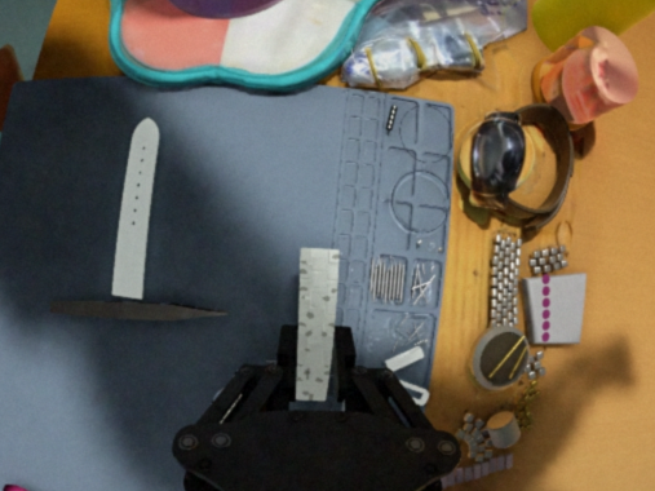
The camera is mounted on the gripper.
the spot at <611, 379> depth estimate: 9.2 inches
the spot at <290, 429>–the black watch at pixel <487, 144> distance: 6.8 inches
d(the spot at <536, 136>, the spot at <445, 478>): 8.5 inches
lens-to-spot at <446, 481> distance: 8.6 inches
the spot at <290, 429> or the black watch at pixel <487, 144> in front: the spot at <290, 429>
